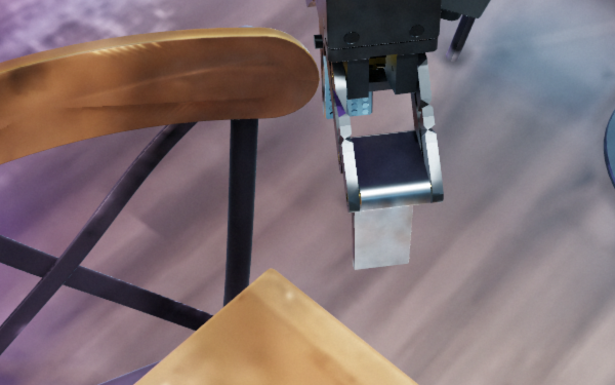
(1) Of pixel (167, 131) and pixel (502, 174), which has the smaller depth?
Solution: pixel (167, 131)
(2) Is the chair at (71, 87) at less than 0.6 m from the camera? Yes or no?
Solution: no
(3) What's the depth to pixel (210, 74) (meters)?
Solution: 0.955 m
